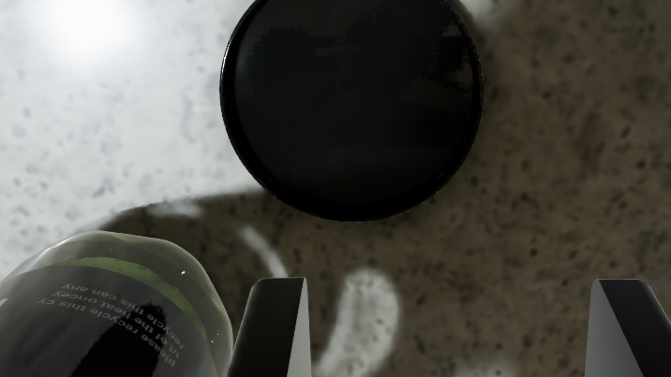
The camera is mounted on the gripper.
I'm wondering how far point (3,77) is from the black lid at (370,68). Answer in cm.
About 11 cm.
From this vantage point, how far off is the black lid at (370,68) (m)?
About 0.24 m.
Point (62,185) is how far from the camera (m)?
About 0.26 m.
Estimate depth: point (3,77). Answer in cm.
About 25 cm.
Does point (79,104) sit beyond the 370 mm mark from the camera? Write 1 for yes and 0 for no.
0
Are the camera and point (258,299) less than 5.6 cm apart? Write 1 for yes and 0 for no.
0
